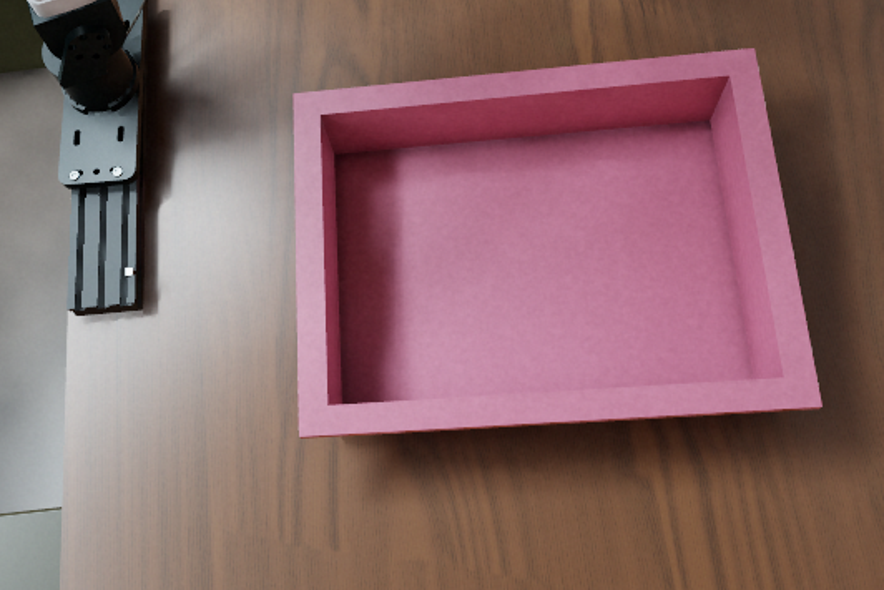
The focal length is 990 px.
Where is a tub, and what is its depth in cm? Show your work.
Location: (589, 290)
Edge pixels: (295, 256), (789, 228)
Apparent span = √((789 − 295)² + (256 − 228)²) = 495 px
Physical span ≈ 36.6 cm
Distance from the camera = focal length × physical span / apparent span = 990 × 36.6 / 495 = 73.2 cm
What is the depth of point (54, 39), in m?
0.775
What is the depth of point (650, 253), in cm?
80.9
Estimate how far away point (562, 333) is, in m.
0.798
